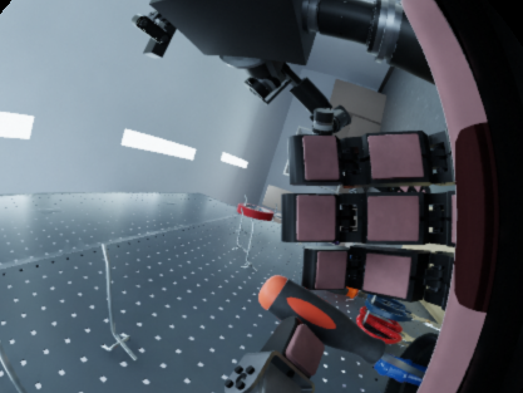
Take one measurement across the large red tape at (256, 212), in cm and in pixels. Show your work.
Actual span ≈ 10.3 cm
Edges: (238, 207), (273, 217)
Apparent span = √((273 − 238)² + (217 − 207)²) = 36 px
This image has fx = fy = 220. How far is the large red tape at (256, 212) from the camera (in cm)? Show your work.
Depth = focal length × actual span ÷ apparent span = 220 × 10.3 ÷ 36 = 62.9 cm
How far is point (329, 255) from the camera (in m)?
0.13
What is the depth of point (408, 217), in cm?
9.4
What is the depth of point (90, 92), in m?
1.19
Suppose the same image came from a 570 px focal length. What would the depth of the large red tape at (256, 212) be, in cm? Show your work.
Depth = focal length × actual span ÷ apparent span = 570 × 10.3 ÷ 36 = 163.1 cm
